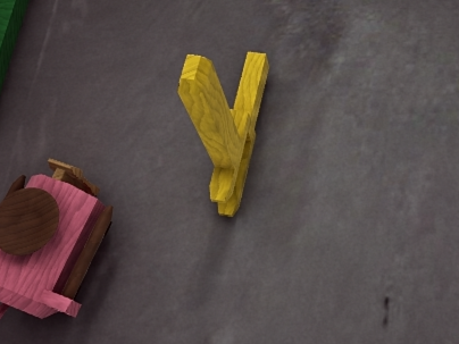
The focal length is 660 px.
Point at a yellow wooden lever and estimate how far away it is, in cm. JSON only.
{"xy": [228, 149], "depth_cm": 35.5}
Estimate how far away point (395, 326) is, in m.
0.361
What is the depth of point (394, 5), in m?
0.444
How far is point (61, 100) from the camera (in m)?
0.447
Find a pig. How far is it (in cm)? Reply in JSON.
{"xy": [31, 224], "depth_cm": 35.5}
